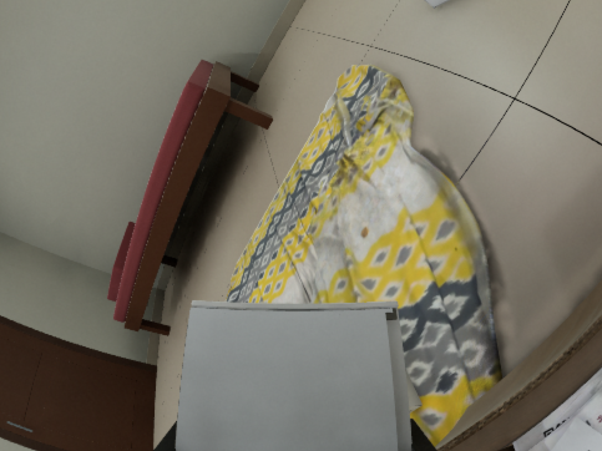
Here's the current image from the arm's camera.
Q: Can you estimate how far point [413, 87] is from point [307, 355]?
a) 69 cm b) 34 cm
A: a
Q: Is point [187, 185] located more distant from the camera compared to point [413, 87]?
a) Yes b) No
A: a
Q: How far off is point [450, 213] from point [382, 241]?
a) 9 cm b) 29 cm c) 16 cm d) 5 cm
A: c
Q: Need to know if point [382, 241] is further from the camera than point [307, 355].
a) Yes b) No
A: a
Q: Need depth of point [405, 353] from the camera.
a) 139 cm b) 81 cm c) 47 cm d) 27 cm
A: c
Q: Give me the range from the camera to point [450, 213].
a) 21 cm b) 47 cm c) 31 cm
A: b
